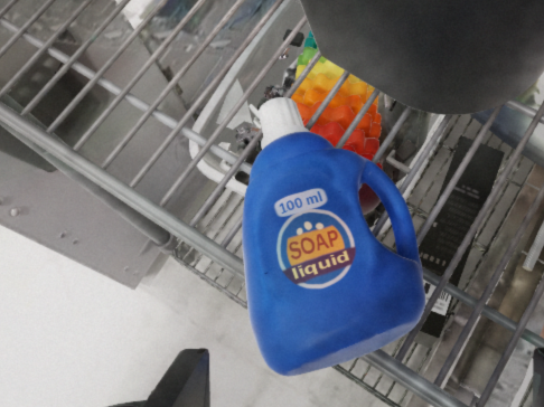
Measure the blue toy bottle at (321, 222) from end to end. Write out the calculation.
Actual size ≈ 10.0 cm
Opposite edges: (305, 132), (348, 361)
Size in the image = √((348 - 305)² + (361 - 132)²) = 233 px
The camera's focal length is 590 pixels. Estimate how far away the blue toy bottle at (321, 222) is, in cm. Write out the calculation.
Depth = focal length × actual size / size in the image = 590 × 10.0 / 233 = 25.3 cm
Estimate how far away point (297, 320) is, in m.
0.224
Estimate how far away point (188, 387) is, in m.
0.135
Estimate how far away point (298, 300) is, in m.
0.227
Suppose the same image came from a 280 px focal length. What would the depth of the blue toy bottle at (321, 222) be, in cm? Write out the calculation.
Depth = focal length × actual size / size in the image = 280 × 10.0 / 233 = 12.0 cm
